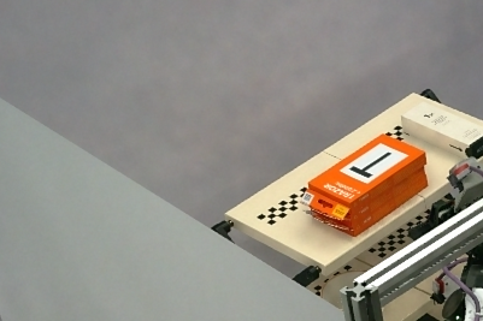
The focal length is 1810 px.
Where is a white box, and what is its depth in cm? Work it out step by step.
Location: (448, 126)
Opposite edges: (440, 148), (454, 115)
Apparent span = √((454 − 440)² + (148 − 115)²) = 36 px
True span ≈ 6.4 cm
Depth = focal length × true span / apparent span = 1810 × 6.4 / 36 = 321.8 cm
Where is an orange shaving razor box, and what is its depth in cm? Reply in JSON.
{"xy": [406, 182], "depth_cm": 297.2}
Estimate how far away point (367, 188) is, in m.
2.911
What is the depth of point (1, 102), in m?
2.476
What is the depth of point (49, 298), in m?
2.726
